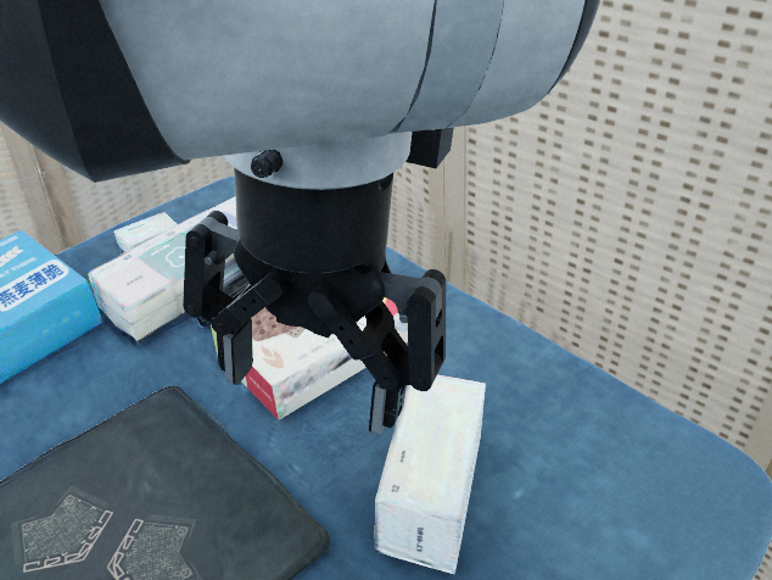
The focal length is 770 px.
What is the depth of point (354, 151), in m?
0.314
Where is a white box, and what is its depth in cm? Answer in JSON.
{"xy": [413, 477], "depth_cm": 53.0}
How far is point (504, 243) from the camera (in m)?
1.115
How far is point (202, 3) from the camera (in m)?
0.170
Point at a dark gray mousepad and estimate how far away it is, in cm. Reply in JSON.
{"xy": [85, 525], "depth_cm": 57.9}
